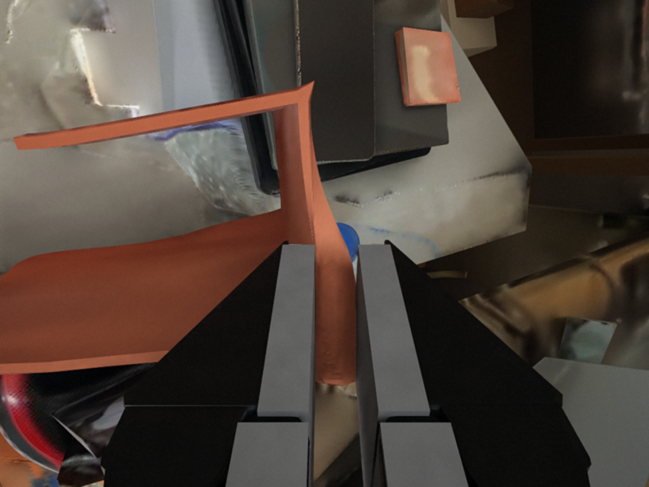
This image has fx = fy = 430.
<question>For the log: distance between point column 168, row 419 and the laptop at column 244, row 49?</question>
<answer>397 millimetres</answer>
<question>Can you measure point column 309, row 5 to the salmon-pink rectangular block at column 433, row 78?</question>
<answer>133 millimetres</answer>
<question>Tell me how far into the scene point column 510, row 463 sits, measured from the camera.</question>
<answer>45 millimetres</answer>
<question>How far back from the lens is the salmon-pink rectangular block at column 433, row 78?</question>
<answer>405 millimetres</answer>
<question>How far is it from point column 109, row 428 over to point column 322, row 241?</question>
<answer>241 millimetres</answer>
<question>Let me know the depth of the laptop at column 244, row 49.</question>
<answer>391 millimetres</answer>
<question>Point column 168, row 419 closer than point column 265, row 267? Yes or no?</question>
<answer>Yes</answer>
